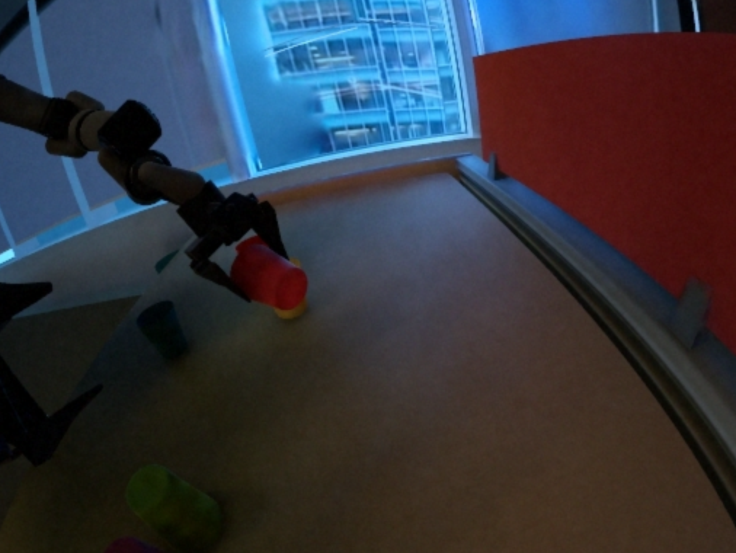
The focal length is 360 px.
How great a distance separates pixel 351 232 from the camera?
2.789 feet

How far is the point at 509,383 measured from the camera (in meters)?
0.378

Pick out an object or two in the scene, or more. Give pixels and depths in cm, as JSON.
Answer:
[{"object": "blue plastic cup", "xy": [168, 322], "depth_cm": 50.6}, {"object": "green plastic cup", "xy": [197, 527], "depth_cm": 24.8}]

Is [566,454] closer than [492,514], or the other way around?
[492,514]

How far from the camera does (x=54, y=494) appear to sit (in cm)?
29.4

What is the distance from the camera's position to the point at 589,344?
0.394 m

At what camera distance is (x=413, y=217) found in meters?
0.856

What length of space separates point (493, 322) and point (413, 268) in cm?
20.9

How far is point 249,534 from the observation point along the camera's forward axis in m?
0.268

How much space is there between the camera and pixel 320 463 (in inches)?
13.22

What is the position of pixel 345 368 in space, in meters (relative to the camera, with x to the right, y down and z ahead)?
(-0.030, 0.121, 0.456)

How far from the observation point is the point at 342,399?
0.411 m

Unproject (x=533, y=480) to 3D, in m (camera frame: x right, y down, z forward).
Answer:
(0.154, 0.190, 0.269)

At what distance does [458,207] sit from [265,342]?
22.77 inches

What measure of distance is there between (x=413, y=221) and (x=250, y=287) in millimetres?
505

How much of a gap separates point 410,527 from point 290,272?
299 mm

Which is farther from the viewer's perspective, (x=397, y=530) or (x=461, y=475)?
(x=461, y=475)

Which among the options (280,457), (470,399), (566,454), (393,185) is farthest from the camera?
(393,185)
